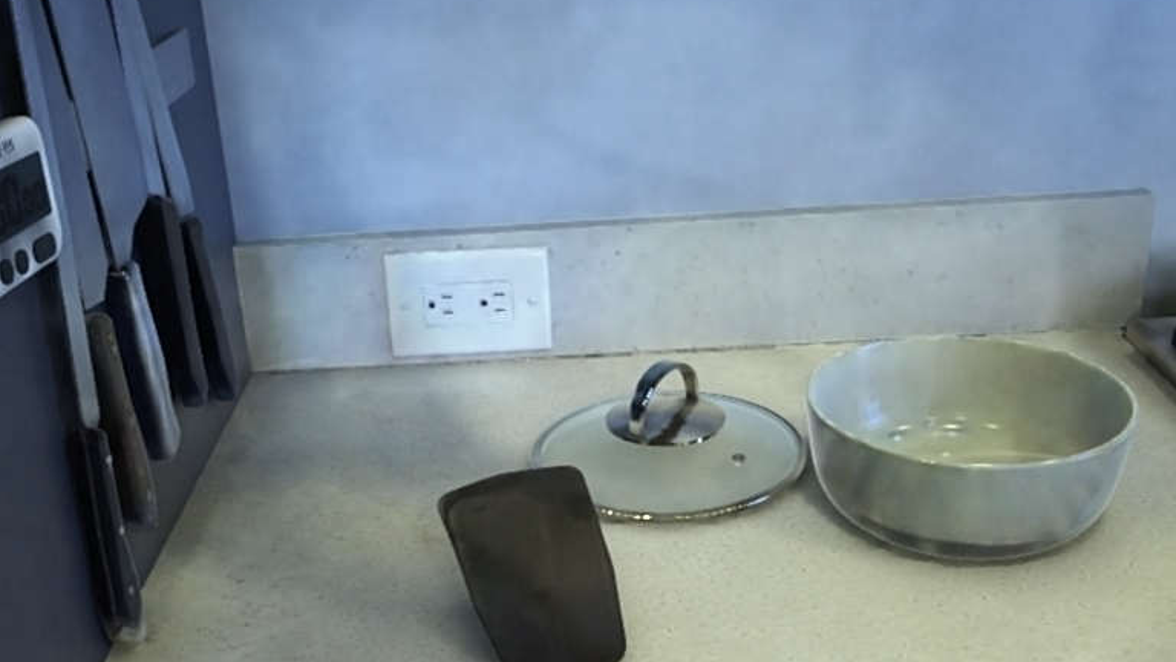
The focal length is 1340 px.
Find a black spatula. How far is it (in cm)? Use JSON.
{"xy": [519, 564], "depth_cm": 69.2}
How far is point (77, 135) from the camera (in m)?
0.662
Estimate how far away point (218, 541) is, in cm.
80.8
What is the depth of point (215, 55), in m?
0.966
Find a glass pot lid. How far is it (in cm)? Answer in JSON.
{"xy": [669, 468], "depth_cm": 81.4}
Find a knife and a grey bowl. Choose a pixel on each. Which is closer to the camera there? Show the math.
Knife: pixel (92, 460), depth ≈ 65.7 cm
Grey bowl: pixel (1011, 408), depth ≈ 83.7 cm
Compare the depths: 65.7 < 83.7
Answer: knife
